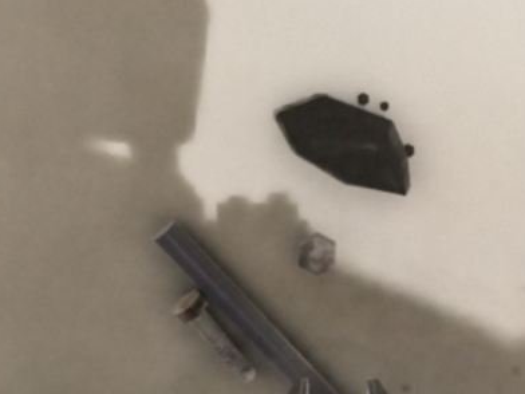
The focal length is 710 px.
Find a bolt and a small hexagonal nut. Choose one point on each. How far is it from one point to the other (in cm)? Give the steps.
Bolt: at (193, 311), depth ≈ 20.7 cm
Small hexagonal nut: at (304, 260), depth ≈ 20.7 cm
Gap across the image ≈ 3.6 cm
Depth gap = 20.7 − 20.7 = 0.0 cm
Total distance = √(gap across the image² + depth gap²) = √(3.6² + 0.0²) = 3.6 cm
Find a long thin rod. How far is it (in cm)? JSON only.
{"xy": [287, 365], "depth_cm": 21.6}
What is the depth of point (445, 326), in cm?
22.1
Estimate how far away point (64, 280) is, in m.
0.21
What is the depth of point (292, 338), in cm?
22.3
